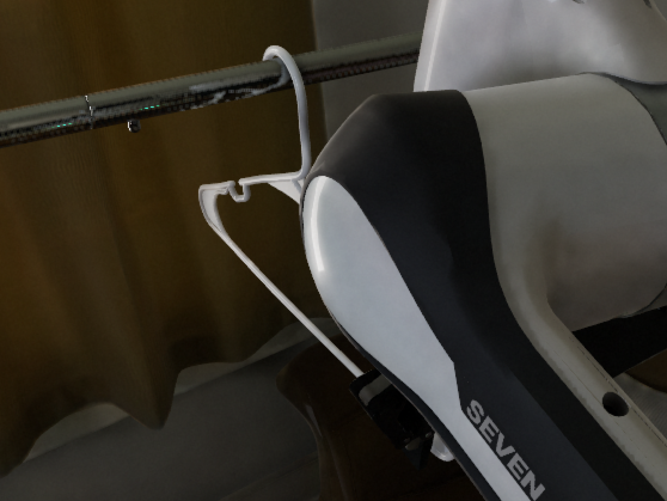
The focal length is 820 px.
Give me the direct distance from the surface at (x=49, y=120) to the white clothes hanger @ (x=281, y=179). 183 millimetres
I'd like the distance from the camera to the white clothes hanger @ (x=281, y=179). 645 millimetres
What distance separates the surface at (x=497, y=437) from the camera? 230 millimetres
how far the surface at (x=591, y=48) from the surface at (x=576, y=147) 61 millimetres
